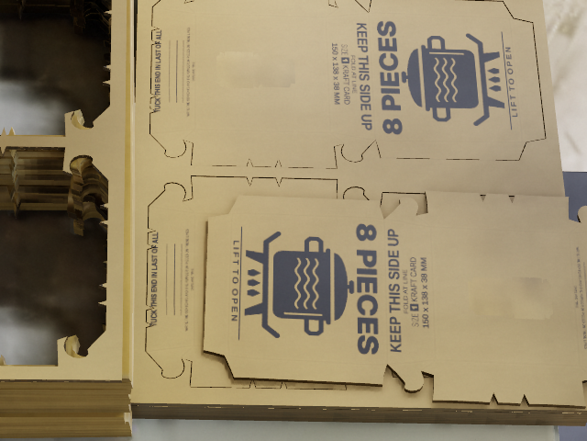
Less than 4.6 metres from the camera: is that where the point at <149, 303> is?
Yes.

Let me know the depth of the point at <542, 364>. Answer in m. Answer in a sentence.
In this image, the depth of the point at <542, 364> is roughly 2.05 metres.

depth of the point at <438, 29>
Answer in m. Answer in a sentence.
The distance from the camera to the point at <438, 29> is 2.29 metres.

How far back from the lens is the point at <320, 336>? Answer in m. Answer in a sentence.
The point at <320, 336> is at a depth of 2.06 metres.

